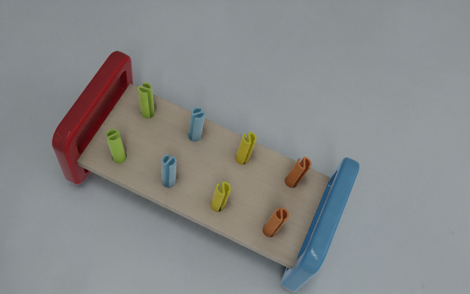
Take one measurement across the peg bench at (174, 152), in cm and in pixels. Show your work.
Actual span ~ 23.2 cm
Endpoints: (74, 103), (335, 231)
Span in pixels = sqrt((335 - 74)**2 + (231 - 103)**2) = 291 px
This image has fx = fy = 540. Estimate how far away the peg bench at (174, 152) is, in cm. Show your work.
Distance from the camera = focal length * actual span / span in pixels = 540 * 23.2 / 291 = 43.1 cm
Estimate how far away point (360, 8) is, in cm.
64.7
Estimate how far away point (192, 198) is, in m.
0.458
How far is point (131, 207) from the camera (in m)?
0.503
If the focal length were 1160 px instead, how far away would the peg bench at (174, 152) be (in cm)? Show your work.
Distance from the camera = focal length * actual span / span in pixels = 1160 * 23.2 / 291 = 92.5 cm
